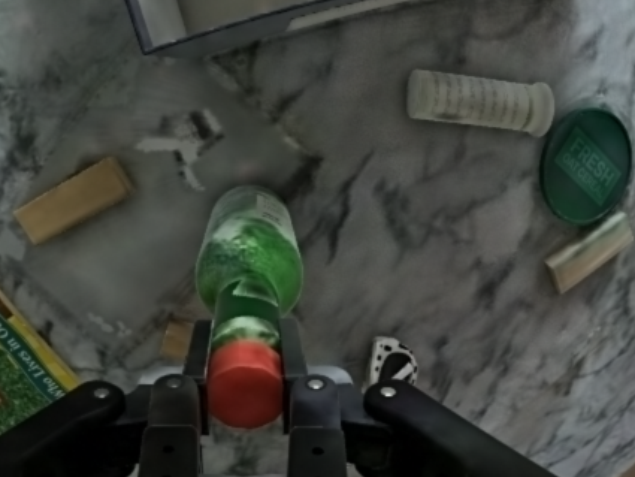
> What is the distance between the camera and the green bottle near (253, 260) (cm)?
20.0 centimetres.
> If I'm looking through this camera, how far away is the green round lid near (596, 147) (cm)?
31.8 centimetres.
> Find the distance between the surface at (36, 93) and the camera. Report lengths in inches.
10.5 inches.
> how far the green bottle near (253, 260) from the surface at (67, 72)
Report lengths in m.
0.178 metres.
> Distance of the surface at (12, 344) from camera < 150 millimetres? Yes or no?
No.
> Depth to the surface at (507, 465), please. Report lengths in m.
0.096 metres.
